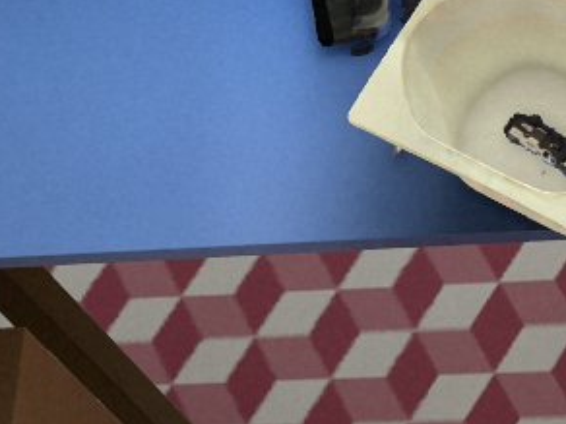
I want to know how far the spot at (514, 59) is from the white plastic tub located at (450, 93).
approximately 0.05m
Give me the depth of the spot at (390, 78).
approximately 1.66m
the depth at the white plastic tub located at (450, 93)?
approximately 1.72m
How far is the spot at (471, 66) away from the spot at (493, 95)?
approximately 0.03m
How far into the scene is the spot at (493, 95), counting from the camera?
approximately 1.74m
